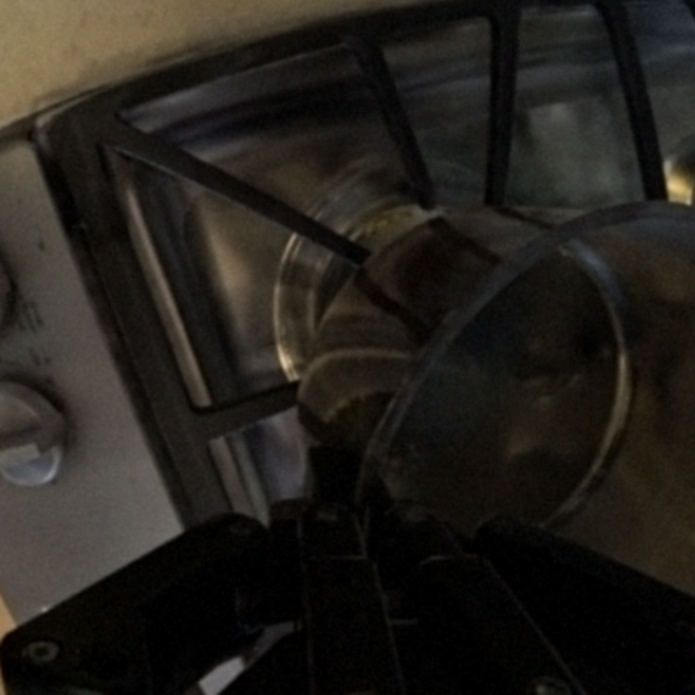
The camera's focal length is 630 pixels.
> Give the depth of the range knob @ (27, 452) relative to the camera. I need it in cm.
23.3 centimetres
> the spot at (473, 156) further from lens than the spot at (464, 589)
yes
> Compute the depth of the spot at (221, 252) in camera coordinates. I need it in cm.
31.4 centimetres
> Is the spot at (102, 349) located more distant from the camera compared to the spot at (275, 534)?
yes
